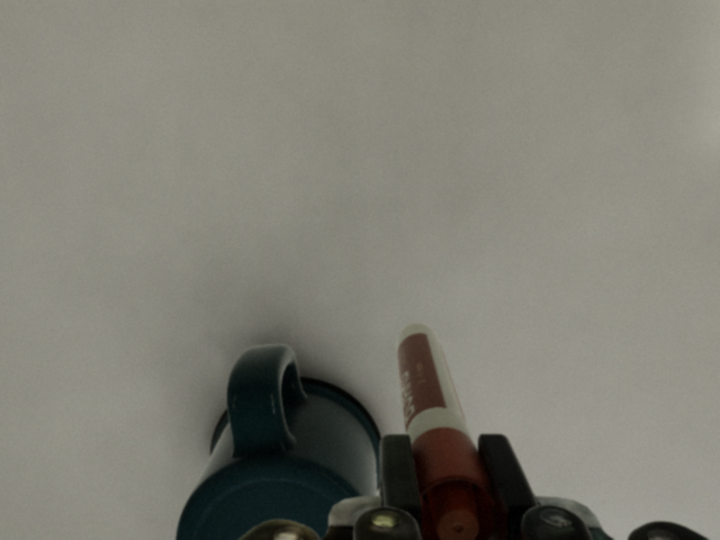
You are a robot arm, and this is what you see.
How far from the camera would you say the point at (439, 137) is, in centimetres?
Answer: 36.4 centimeters.
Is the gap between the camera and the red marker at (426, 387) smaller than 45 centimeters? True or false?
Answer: True.
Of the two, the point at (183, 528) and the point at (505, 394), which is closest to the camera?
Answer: The point at (183, 528).
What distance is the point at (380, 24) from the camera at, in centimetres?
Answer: 35.2 centimeters.
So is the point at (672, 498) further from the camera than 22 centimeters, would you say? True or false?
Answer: True.
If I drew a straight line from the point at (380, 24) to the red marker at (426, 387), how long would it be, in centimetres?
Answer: 22.3 centimeters.
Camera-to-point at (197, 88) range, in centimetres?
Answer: 36.0 centimeters.
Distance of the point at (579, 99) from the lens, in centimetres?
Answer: 35.9 centimeters.
